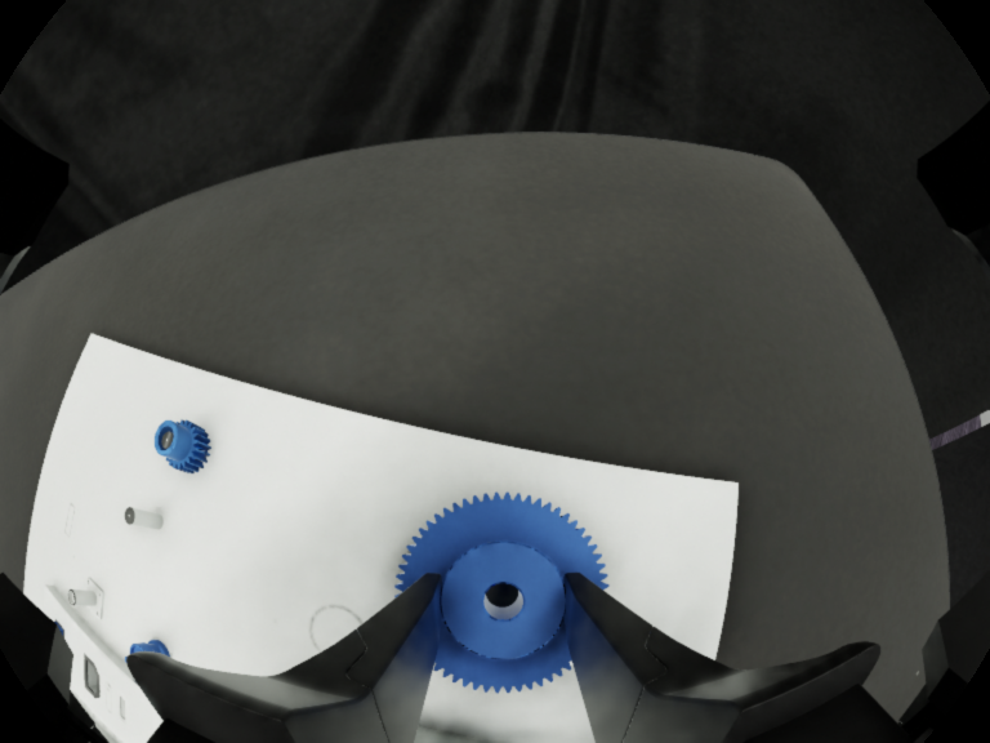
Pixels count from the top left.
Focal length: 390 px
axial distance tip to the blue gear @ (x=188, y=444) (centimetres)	3.2
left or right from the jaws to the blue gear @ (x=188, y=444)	left
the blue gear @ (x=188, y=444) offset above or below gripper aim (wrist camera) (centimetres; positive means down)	-2.7
